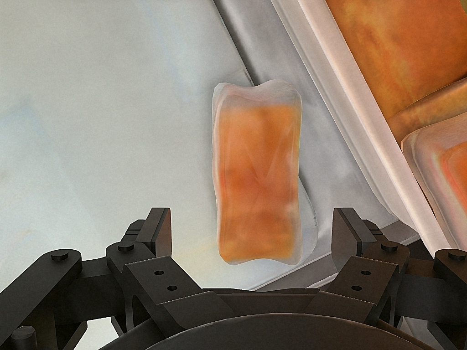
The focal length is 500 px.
the small orange pork block at (251,177), width
Tell me briefly.

The small orange pork block at (251,177): about 4.5 cm.

Guess how far the small orange pork block at (251,177) is from the lens. Tell me briefly.

24.4 cm from the camera.

Tell me how long the small orange pork block at (251,177) is, end to end. Tell me briefly.

Around 9.1 cm long.

